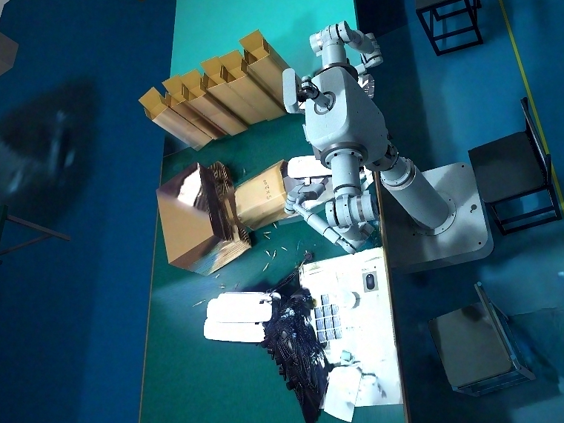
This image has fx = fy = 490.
The segment joining the brown cardboard sleeve at (257, 212) and the upright brown carton at (238, 74) has a length of 0.76m.
Between the white board at (367, 341) and the brown cardboard sleeve at (257, 212), the one more in the foreground is the white board.
From the look of it, the chair at (470, 328) is 2.15m from the camera.
Ranking the upright brown carton at (238, 74) and the white sheet at (342, 377) by depth, the farther comes out as the upright brown carton.
